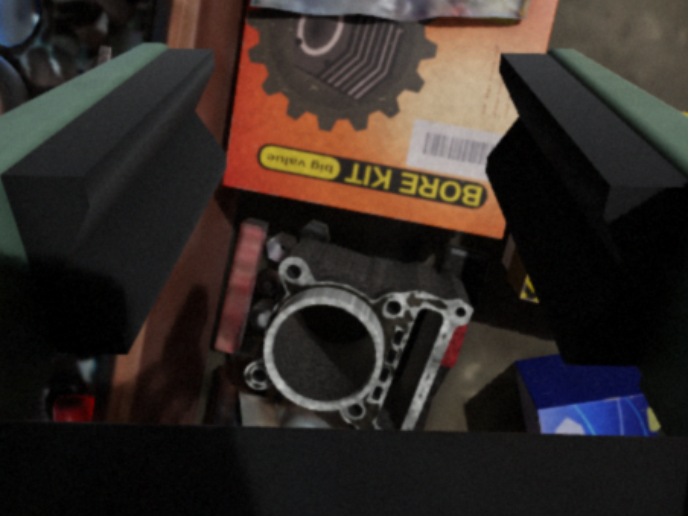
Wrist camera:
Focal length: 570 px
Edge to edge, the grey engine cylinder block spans 10.8 cm.
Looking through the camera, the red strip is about 41.4 cm away.
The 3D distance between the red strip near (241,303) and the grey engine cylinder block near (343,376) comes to 9.5 cm.
